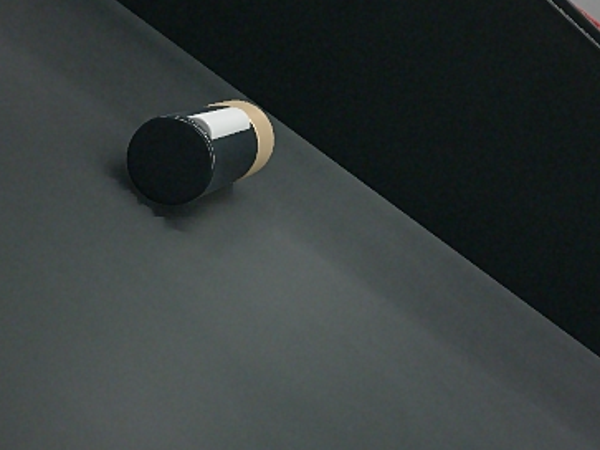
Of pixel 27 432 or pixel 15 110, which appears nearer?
pixel 27 432

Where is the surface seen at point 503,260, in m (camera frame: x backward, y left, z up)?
(-0.399, -0.058, -0.010)

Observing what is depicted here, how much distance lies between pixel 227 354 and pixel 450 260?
0.640 ft

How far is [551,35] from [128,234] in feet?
0.66

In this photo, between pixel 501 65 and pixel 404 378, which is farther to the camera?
pixel 501 65

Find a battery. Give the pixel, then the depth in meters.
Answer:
[161,162], 0.213 meters

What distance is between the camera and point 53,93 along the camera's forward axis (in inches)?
8.93

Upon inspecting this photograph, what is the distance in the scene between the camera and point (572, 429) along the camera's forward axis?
308mm

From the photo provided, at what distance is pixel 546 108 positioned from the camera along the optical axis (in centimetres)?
37.9

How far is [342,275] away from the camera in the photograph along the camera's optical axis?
10.61 inches

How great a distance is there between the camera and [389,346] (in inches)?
9.86

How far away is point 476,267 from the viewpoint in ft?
1.30

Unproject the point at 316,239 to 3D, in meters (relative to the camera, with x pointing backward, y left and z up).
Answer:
(-0.279, -0.003, -0.003)

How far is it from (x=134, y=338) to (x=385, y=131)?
8.28 inches

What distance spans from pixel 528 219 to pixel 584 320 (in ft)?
0.14

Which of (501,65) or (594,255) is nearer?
(501,65)

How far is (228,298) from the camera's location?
205mm

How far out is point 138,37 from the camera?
0.32m
